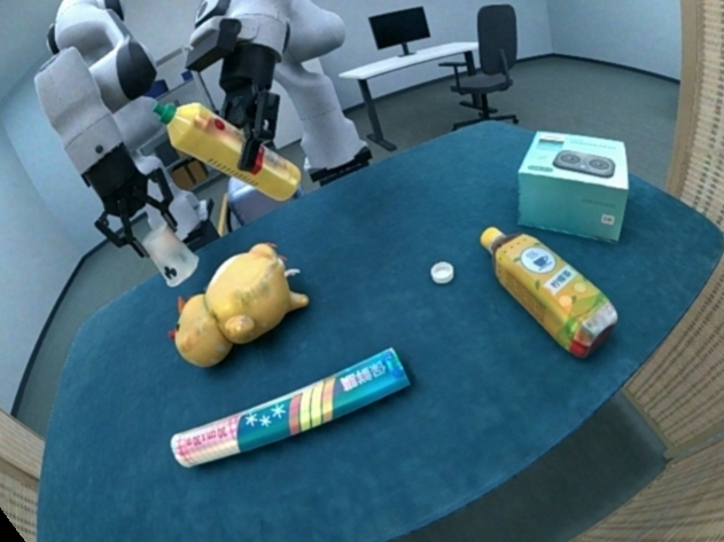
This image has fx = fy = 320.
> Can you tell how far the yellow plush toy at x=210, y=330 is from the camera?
Looking through the camera, the yellow plush toy at x=210, y=330 is about 15.0in away.
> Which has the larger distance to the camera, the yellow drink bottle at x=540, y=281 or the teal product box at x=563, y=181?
Comparing the yellow drink bottle at x=540, y=281 with the teal product box at x=563, y=181, the object at greater depth is the teal product box.
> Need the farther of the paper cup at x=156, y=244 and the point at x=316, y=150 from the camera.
Depth comparison of the paper cup at x=156, y=244 and the point at x=316, y=150: the farther is the point at x=316, y=150.
